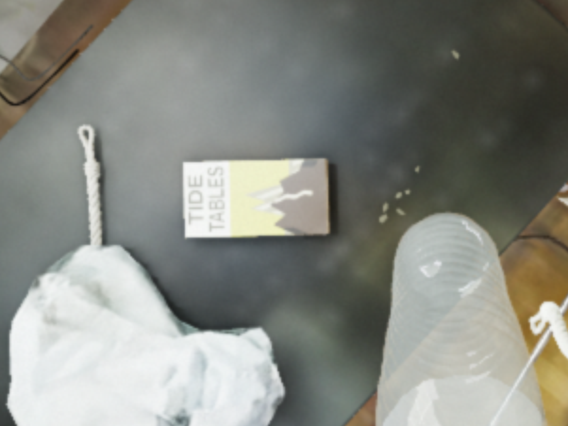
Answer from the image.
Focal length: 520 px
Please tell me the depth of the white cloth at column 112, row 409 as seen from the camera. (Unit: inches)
Somewhere near 26.4 inches.

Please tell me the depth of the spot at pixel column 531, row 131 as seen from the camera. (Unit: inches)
Somewhere near 23.4 inches.

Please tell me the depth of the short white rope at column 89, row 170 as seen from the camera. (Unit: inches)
Somewhere near 28.4 inches.

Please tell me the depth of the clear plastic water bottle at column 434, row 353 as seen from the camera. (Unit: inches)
Somewhere near 6.9 inches.

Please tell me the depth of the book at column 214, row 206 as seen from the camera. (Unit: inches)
Somewhere near 26.7 inches.

